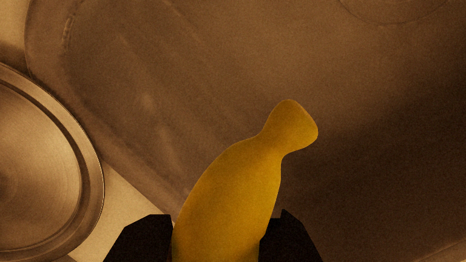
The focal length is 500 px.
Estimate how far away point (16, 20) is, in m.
0.157
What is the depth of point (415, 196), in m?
0.227
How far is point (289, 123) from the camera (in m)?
0.101
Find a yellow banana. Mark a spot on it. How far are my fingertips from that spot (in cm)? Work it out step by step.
Where the fingertips would meet: pixel (217, 238), depth ~ 13.0 cm
Yellow banana: pixel (241, 206), depth ~ 10.5 cm
Forward = object depth - fingertip depth = 10.5 - 13.0 = -2.5 cm
Right of the fingertips ~ 0.6 cm
Down from the fingertips ~ -1.2 cm
Distance = sqrt(forward**2 + right**2 + down**2) = sqrt((-2.5)**2 + 0.6**2 + (-1.2)**2) = 2.8 cm
